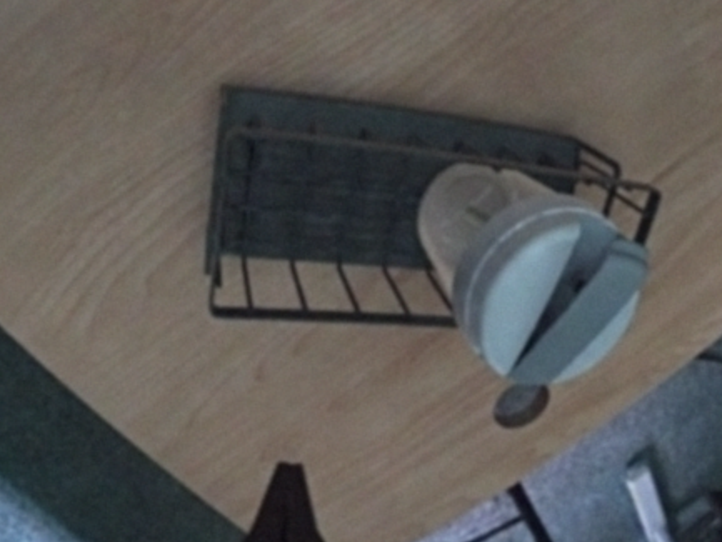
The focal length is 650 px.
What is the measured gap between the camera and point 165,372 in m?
0.43

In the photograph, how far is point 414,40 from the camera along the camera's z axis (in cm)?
36.5

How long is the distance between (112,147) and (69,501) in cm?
112.6

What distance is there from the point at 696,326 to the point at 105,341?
47.9 cm

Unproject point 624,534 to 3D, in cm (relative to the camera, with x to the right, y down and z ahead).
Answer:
(78.6, 76.8, 172.0)

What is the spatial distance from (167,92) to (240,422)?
0.24 meters

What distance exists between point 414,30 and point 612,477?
1518mm

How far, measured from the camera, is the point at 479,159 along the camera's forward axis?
0.30m

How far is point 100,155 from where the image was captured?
0.35m

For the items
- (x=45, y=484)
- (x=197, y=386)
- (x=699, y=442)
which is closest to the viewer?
(x=197, y=386)

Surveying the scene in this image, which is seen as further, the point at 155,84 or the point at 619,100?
the point at 619,100

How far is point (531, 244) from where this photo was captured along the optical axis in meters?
0.25

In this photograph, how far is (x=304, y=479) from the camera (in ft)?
0.50

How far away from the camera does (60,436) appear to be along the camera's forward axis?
3.739 ft

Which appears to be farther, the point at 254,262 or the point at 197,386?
the point at 197,386

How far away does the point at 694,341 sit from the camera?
21.01 inches

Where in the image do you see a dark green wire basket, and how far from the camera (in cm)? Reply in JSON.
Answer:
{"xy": [377, 160], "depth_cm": 36.9}

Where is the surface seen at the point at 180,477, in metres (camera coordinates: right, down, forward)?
(-0.137, 0.159, 0.472)
